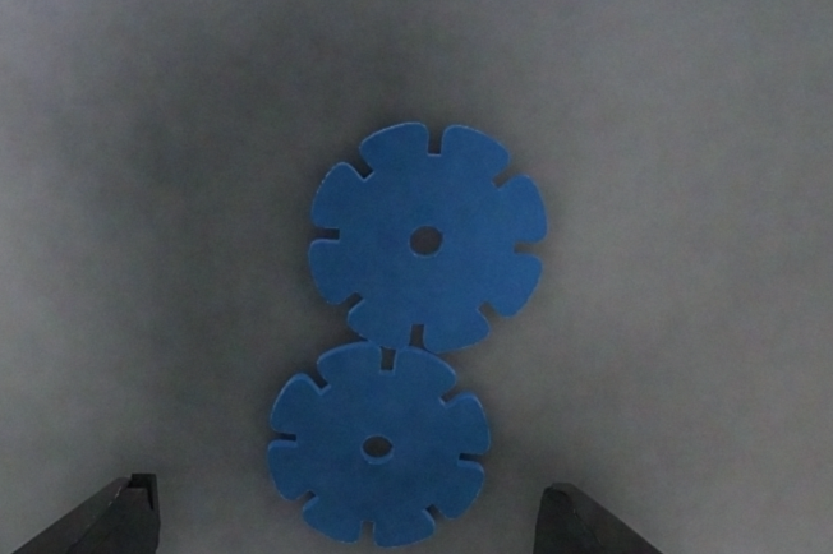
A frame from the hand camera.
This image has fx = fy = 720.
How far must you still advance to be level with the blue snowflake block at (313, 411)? around 0.6in
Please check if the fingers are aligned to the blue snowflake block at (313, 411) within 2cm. yes
